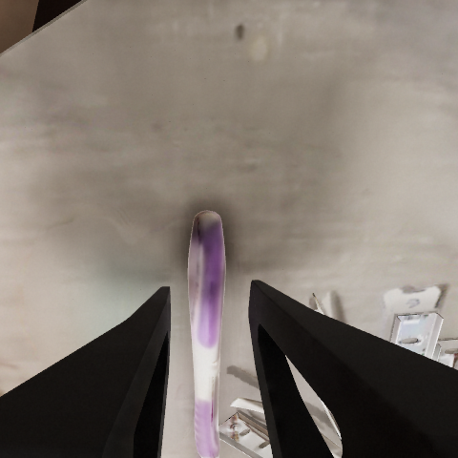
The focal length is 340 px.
| required lateral move for the surface at [14, 287] | left |
| the surface at [60, 93] vertical offset from gripper line, gripper frame (inches) | 2.5 up |
| the surface at [60, 93] approach-axis distance ahead of gripper (inches) | 0.6 |
| TCP to the surface at [14, 287] along tool axis (inches) | 0.6 |
